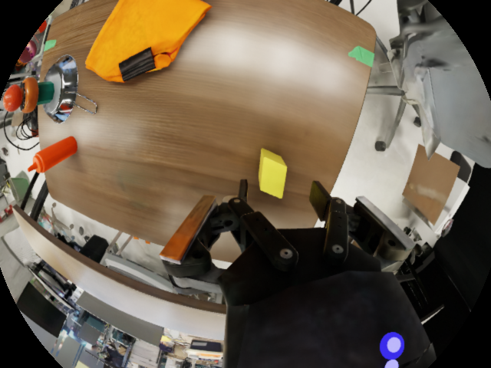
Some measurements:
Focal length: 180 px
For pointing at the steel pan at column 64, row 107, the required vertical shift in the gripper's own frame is up.
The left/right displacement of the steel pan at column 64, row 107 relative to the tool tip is 347 millimeters left.
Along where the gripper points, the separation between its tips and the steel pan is 53 millimeters.
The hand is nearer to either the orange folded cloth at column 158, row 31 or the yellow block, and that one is the yellow block.
